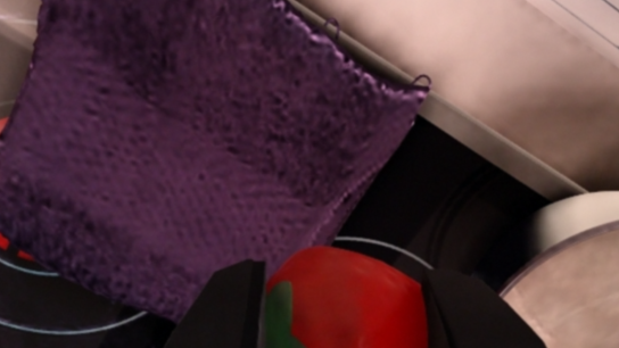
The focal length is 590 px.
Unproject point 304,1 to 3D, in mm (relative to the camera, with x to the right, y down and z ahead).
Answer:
(-1, -50, 171)

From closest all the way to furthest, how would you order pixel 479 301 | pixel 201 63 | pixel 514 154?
pixel 479 301
pixel 201 63
pixel 514 154

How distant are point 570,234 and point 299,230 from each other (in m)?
0.08

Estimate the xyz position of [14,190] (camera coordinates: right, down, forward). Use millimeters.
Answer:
(-87, 5, 178)

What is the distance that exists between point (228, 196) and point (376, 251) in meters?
0.05

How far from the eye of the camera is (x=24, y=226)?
182 mm

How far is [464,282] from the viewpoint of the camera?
0.12 meters

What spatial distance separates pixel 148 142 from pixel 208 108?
0.02m

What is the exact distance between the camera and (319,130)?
0.17 meters

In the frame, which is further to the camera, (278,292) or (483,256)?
(483,256)

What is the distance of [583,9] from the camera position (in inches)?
4.86

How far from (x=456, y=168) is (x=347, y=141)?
4.0 cm

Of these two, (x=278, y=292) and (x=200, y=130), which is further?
(x=200, y=130)

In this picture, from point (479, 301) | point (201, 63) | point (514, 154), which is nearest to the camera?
point (479, 301)

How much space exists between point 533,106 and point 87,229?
142 millimetres

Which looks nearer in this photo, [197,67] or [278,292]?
[278,292]

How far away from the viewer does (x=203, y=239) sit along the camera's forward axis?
182 millimetres

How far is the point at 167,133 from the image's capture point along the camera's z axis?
17.0 cm

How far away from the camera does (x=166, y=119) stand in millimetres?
169

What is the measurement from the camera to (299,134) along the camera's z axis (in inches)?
6.63

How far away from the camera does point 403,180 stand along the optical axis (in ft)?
0.61

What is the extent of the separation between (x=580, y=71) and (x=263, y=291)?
12.0 cm

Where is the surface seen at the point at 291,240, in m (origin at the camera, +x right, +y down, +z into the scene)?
(-0.005, 0.020, 0.180)
